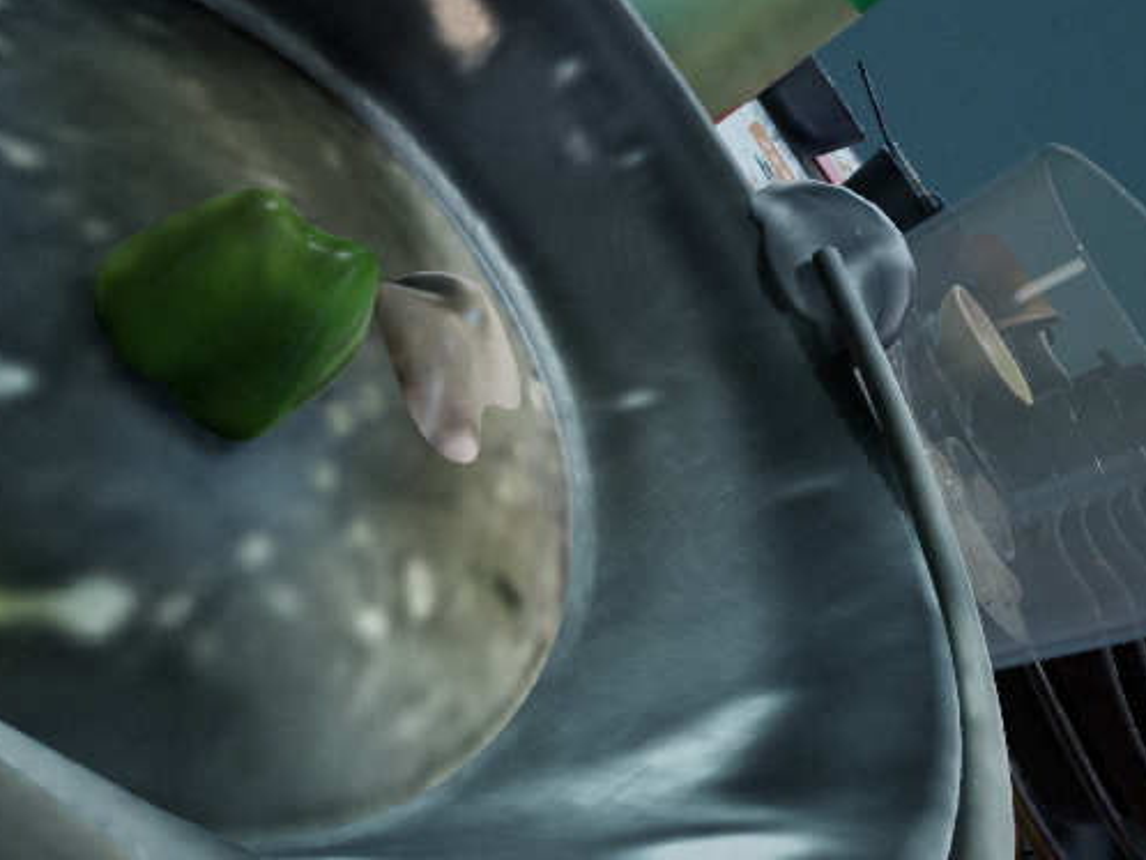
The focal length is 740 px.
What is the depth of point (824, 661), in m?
0.093
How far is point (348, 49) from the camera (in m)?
0.158
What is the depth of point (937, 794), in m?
0.064
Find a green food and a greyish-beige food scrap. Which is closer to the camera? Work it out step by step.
Green food: at (256, 290), depth ≈ 9.5 cm
Greyish-beige food scrap: at (447, 332), depth ≈ 13.7 cm
Depths: 9.5 < 13.7
Answer: green food
